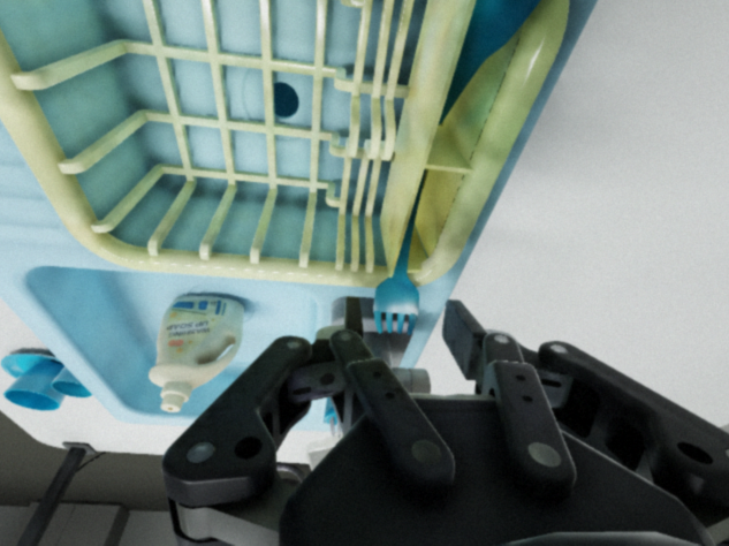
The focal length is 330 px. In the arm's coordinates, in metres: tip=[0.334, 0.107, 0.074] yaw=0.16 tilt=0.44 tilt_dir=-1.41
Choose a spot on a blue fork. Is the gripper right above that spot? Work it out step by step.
Blue fork: pixel (388, 297)
Spot straight below the gripper: (399, 303)
Gap right in the picture ≈ -0.006 m
Gap up in the picture ≈ 0.002 m
Picture right, in the arm's axes = (cos(yaw), sin(yaw)) = (cos(0.16), sin(0.16)) = (0.987, 0.159)
Picture up, in the arm's axes = (-sin(yaw), cos(yaw)) = (-0.159, 0.987)
Move = gap right * picture right + gap up * picture up = -0.006 * (0.987, 0.159) + 0.002 * (-0.159, 0.987) = (-0.006, 0.001) m
Target = tip + move = (0.334, 0.107) + (-0.006, 0.001) = (0.328, 0.108) m
Distance to move = sqrt((-0.006)^2 + 0.001^2) = 0.006 m
Lined up (within 0.02 m)? 0.006 < 0.02, so yes
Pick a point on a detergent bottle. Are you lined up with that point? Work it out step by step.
Detergent bottle: pixel (188, 319)
Spot straight below the gripper: (399, 303)
Gap right in the picture ≈ -0.150 m
Gap up in the picture ≈ -0.081 m
Picture right, in the arm's axes = (cos(yaw), sin(yaw)) = (cos(0.16), sin(0.16)) = (0.987, 0.159)
Picture up, in the arm's axes = (-sin(yaw), cos(yaw)) = (-0.159, 0.987)
Move = gap right * picture right + gap up * picture up = -0.150 * (0.987, 0.159) + (-0.081) * (-0.159, 0.987) = (-0.135, -0.104) m
Target = tip + move = (0.334, 0.107) + (-0.135, -0.104) = (0.199, 0.003) m
Distance to move = sqrt((-0.135)^2 + (-0.104)^2) = 0.170 m
Lined up (within 0.02 m)? 0.170 >= 0.02, so no
